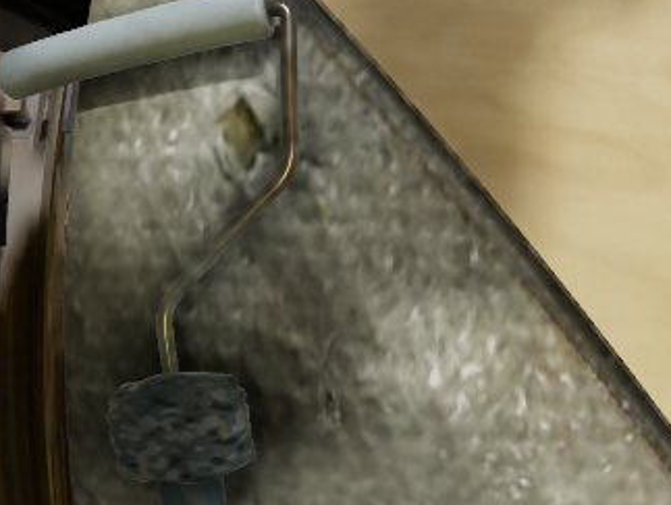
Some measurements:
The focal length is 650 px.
Can you tell if the surface at (25,331) is closer to the camera than the surface at (393,497)?
=> no
Give me the range from the camera to the surface at (445,240). Use meters. Use a full sentence.
=> Along the camera's viewing axis, the surface at (445,240) is 0.213 meters out.
How far is the paint roller at (163,439) from me, looking through this camera? Use meters. Use a full sentence.
=> Relative to the camera, the paint roller at (163,439) sits at a depth of 0.202 meters.
Depth reading at the surface at (399,208)? Use meters. Use a full sentence.
=> The surface at (399,208) lies at roughly 0.215 meters from the camera.
How far is the paint roller at (163,439) located from the surface at (393,497)? Use meters. Use a full sentence.
=> As the crow flies, the paint roller at (163,439) to the surface at (393,497) is 0.083 meters.
